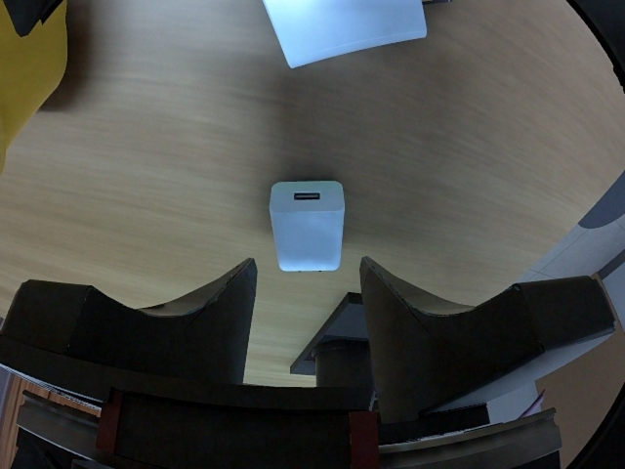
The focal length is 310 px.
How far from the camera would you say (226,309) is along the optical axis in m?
0.102

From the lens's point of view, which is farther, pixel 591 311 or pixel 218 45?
pixel 218 45

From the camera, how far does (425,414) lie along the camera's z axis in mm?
67

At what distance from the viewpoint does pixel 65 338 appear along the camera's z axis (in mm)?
31

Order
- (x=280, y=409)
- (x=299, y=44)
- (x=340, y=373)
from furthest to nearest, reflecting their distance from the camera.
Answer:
(x=340, y=373), (x=299, y=44), (x=280, y=409)

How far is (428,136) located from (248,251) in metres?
0.132

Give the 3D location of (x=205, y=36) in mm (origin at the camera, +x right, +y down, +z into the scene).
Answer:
(-42, -79, 101)

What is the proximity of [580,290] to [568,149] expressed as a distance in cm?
16.3

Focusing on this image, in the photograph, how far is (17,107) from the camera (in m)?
0.068

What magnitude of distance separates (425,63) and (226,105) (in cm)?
8.8

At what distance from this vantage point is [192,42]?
102mm

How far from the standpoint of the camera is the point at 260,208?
0.570 ft

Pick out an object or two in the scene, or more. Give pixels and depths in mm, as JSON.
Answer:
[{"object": "white plug", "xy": [314, 208], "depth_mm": 144}]

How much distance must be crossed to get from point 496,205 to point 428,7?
0.128 metres

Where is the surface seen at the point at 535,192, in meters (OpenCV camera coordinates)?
(0.143, -0.027, 0.162)

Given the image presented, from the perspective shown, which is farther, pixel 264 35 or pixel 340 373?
pixel 340 373

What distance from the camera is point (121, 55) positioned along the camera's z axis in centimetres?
10.1

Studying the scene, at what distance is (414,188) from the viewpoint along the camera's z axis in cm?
16.3
